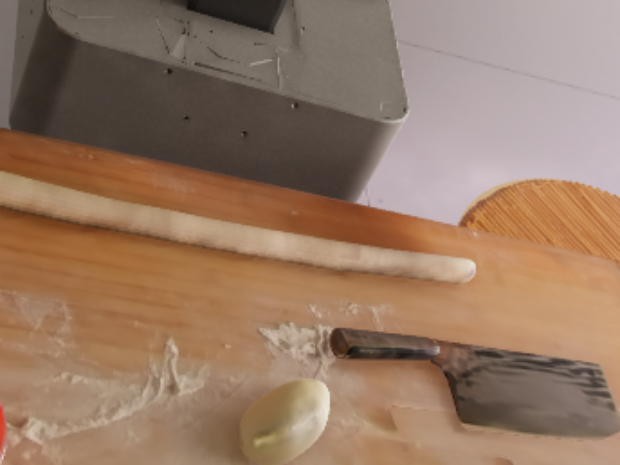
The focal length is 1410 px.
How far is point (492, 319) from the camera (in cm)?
135.9
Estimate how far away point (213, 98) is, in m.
1.792
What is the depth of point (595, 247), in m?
1.844
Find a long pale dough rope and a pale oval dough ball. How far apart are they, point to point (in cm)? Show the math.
Long pale dough rope: pixel (31, 190), depth ≈ 121.4 cm
Pale oval dough ball: pixel (262, 424), depth ≈ 113.0 cm
Difference in the image plane ≈ 28.2 cm
Depth difference = 121.4 - 113.0 = 8.4 cm
Distance = √(difference in the image plane² + depth difference²) = √(28.2² + 8.4²) = 29.4 cm
